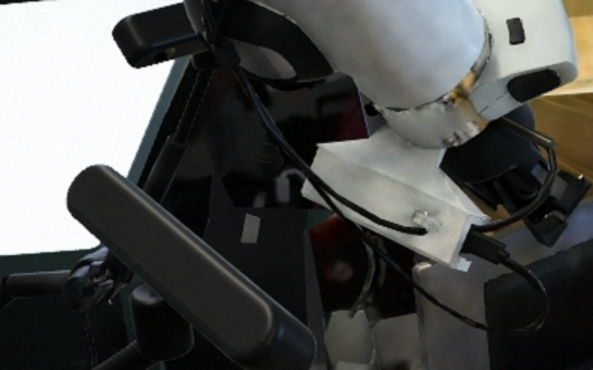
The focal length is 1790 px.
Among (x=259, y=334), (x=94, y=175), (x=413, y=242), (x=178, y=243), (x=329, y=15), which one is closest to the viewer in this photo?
(x=259, y=334)

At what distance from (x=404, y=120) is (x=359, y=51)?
72mm

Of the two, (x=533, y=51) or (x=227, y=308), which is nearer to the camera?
(x=227, y=308)

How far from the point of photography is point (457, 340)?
1.292 meters

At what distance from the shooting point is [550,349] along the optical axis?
1343mm

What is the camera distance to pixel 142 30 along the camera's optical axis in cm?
128.7

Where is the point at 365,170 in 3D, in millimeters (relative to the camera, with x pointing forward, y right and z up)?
(1121, 43, 9)

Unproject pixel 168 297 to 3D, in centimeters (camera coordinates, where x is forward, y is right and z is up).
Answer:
(78.2, -5.6, -4.9)

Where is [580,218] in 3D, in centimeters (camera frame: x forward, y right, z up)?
(132.5, 21.0, -2.5)

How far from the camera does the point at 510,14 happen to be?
3.608 ft

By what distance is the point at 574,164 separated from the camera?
142.5 centimetres

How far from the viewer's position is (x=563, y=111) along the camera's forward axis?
140.8 cm

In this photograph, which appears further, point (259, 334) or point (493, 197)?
point (493, 197)

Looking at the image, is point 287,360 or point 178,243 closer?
point 287,360

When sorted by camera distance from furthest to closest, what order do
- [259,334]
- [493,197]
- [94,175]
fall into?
1. [493,197]
2. [94,175]
3. [259,334]

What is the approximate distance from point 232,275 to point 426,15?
1.024ft

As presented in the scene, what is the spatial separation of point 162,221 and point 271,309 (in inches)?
3.53

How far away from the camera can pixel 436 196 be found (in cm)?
108.3

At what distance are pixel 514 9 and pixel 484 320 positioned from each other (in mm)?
287

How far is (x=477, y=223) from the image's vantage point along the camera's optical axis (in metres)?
1.072

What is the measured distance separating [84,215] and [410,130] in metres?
0.313

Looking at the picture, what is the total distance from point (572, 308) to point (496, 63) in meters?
0.325

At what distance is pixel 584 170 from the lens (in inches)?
56.15
